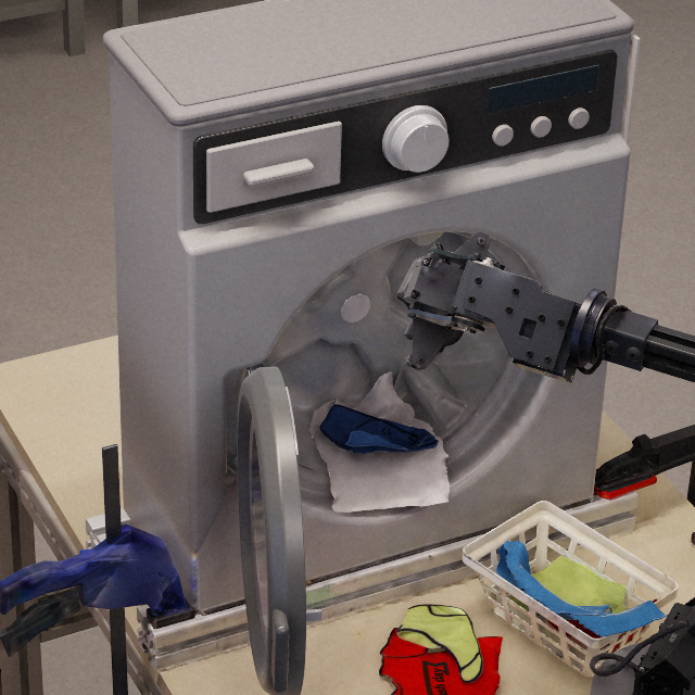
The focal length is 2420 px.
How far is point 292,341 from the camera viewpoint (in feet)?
6.232

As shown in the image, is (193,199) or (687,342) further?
(193,199)

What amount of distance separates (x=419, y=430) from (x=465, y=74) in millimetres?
338

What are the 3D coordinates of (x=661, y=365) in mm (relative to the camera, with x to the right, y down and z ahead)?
(190, 11, 1460)

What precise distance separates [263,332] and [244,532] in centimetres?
14.8

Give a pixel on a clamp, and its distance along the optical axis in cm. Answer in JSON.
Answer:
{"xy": [123, 581], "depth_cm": 181.6}

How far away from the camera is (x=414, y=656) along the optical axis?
6.195 ft

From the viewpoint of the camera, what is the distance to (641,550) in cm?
200.9

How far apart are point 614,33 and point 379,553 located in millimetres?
454

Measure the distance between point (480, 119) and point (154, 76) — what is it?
242 mm

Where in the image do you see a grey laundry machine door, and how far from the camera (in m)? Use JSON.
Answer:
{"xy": [285, 565], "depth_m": 1.564}

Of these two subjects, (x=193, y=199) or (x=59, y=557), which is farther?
(x=59, y=557)

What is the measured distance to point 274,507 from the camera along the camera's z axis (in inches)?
61.76

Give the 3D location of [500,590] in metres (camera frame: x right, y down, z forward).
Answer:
(0.119, 0.190, 1.896)

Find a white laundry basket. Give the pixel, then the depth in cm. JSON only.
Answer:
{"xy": [558, 642], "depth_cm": 190.9}

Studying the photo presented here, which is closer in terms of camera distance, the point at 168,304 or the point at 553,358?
the point at 553,358

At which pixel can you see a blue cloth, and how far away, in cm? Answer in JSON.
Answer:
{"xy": [518, 561], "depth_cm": 191.4}

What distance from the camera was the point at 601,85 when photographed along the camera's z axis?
178.0cm

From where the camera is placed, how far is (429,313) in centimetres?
153.4

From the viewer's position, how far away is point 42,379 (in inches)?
85.96

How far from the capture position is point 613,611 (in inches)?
74.81
